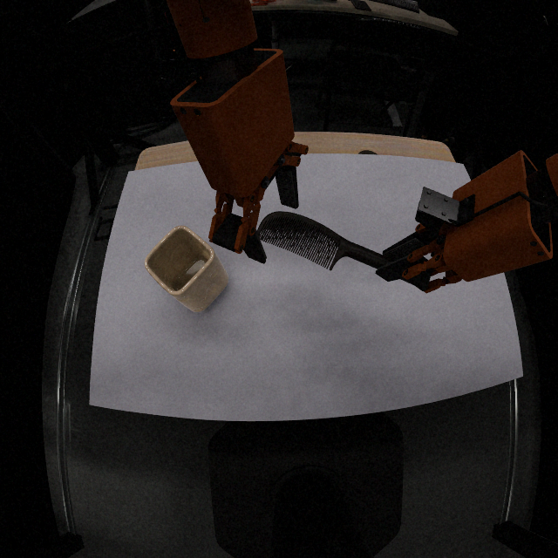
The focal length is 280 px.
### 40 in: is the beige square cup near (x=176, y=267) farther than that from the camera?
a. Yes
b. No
b

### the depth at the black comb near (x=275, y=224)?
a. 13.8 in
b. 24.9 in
a

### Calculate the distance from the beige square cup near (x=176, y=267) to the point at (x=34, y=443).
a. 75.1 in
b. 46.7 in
b

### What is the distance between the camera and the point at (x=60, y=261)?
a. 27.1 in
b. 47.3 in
b

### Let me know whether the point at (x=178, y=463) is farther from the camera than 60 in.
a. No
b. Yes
a

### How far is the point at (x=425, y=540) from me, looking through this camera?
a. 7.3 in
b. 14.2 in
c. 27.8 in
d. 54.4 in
c

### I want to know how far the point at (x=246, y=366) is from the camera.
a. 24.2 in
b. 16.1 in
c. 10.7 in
b

